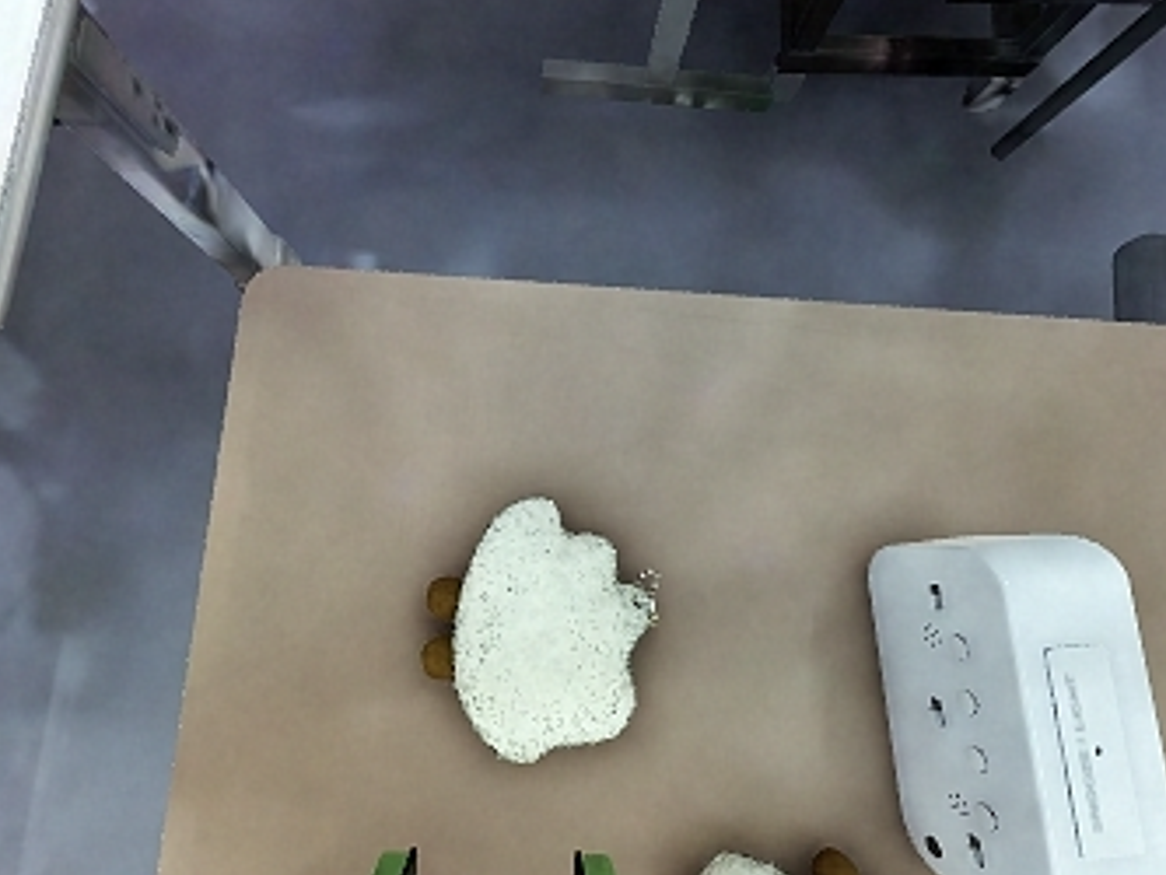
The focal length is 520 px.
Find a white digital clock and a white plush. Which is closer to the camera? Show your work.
White digital clock: pixel (1013, 691), depth ≈ 17.5 cm
White plush: pixel (533, 680), depth ≈ 20.6 cm
Comparison: 17.5 < 20.6
Answer: white digital clock
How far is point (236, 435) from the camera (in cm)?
25.4
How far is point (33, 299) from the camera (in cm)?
118.1
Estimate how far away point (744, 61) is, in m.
1.260
